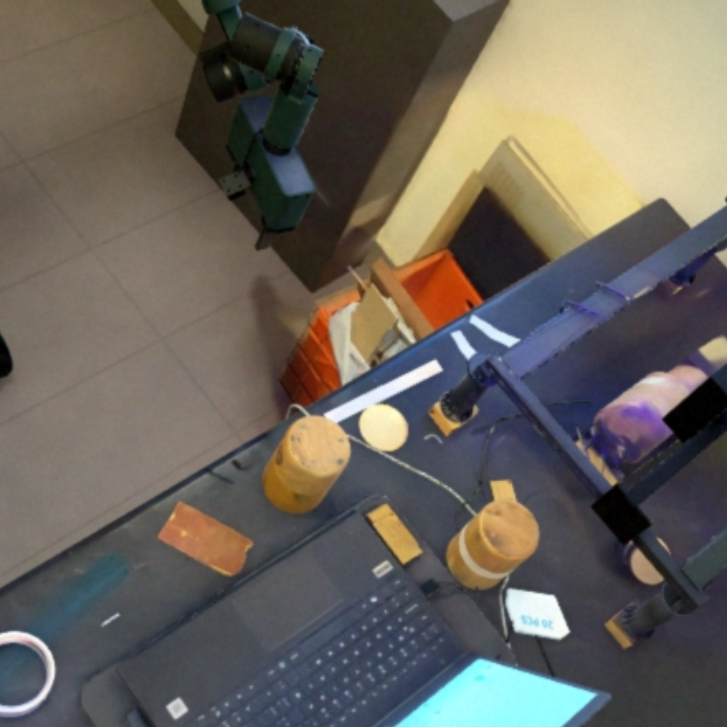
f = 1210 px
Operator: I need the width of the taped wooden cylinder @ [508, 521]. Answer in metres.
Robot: 0.08 metres.
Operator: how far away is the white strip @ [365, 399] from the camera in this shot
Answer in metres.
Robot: 1.71 metres.
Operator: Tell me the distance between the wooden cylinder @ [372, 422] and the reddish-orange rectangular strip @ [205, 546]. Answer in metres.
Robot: 0.31 metres.
